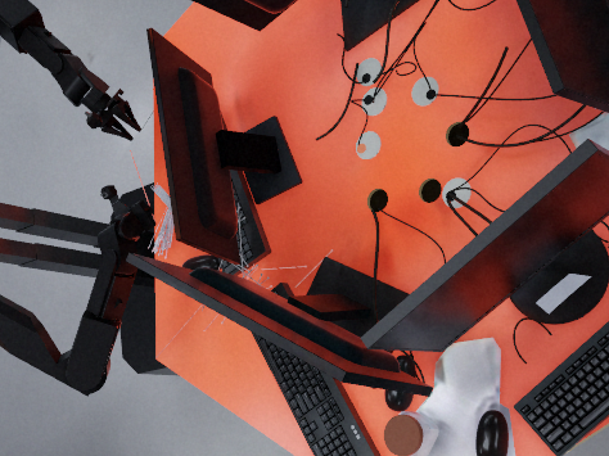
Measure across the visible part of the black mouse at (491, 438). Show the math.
True size ≈ 5.9 cm
Endpoints: (475, 438), (508, 438)
Size in pixels = 508 - 475 = 33 px
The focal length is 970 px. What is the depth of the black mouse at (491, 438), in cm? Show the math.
Depth = focal length × true size / size in pixels = 970 × 5.9 / 33 = 173.4 cm
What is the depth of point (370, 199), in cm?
207.3
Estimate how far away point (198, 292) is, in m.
1.79
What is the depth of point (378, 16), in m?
2.07
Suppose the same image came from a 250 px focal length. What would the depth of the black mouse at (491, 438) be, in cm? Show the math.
Depth = focal length × true size / size in pixels = 250 × 5.9 / 33 = 44.7 cm
